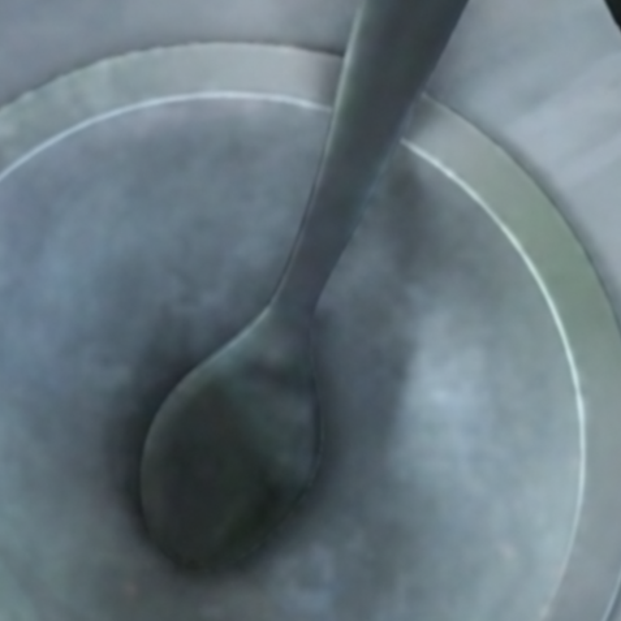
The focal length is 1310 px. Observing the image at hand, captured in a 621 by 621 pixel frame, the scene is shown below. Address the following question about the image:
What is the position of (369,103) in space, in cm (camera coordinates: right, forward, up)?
(1.2, 27.2, 4.2)

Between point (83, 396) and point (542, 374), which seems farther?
point (83, 396)

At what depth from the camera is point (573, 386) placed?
27.4 cm

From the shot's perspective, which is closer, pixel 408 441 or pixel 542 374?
pixel 542 374

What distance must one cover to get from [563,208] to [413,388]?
6.1 centimetres

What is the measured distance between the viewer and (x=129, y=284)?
317 millimetres

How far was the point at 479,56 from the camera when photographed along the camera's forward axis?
28.5 cm

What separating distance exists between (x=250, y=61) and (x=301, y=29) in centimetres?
1.4

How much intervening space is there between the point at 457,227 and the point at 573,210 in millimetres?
25

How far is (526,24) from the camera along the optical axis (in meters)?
0.287

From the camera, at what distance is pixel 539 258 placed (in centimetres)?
27.7

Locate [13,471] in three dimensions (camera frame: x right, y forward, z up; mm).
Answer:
(-70, 304, -38)

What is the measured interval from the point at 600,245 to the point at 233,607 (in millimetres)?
120

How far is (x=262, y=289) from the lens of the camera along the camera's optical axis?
32.4 centimetres

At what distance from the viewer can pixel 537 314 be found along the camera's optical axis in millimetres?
283

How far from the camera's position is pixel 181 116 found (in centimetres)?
28.2

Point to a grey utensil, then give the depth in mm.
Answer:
[257, 393], 301 mm

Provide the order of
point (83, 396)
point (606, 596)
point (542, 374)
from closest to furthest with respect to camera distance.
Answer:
point (606, 596) → point (542, 374) → point (83, 396)
